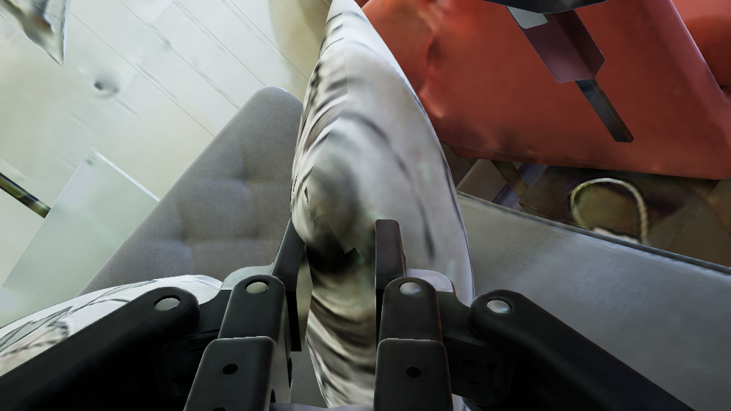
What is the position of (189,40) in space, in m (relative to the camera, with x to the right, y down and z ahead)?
(-0.381, -0.357, 1.008)

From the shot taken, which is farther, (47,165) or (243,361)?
(47,165)

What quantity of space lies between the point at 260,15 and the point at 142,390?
3.536 feet

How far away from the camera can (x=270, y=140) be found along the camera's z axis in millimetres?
817

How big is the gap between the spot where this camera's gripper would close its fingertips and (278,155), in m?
0.698

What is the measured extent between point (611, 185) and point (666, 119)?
0.589ft

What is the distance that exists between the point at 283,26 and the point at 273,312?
3.578 feet

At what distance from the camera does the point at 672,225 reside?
1.923 ft

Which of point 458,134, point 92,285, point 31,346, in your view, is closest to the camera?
point 31,346

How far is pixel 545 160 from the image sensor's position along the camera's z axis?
0.798 m

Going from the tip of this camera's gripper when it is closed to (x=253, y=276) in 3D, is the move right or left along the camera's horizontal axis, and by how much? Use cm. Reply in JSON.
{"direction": "left", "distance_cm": 1.9}

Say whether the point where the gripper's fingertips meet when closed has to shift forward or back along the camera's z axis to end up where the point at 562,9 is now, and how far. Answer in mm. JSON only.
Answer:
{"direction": "forward", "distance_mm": 93}

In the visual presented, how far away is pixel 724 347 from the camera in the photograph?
1.084 ft

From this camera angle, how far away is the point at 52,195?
3.140ft

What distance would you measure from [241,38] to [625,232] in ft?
2.827

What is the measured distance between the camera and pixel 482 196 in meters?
1.367

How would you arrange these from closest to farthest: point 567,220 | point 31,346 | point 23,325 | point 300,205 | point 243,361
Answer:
point 243,361 → point 300,205 → point 31,346 → point 23,325 → point 567,220

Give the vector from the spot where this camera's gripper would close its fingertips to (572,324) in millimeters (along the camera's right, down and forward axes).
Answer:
(192, 93, 265)

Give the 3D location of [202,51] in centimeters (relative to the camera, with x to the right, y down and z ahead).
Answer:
(-35.8, -33.7, 102.1)

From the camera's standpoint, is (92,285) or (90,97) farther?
(90,97)

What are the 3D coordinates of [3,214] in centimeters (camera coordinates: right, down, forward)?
(-72.3, 1.8, 93.0)

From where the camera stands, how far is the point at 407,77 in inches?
34.75

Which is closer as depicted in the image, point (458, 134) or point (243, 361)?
point (243, 361)

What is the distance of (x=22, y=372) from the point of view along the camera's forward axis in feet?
0.262

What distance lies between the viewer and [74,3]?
917mm

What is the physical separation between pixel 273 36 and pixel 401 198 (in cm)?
100.1

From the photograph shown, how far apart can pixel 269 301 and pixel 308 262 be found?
37mm
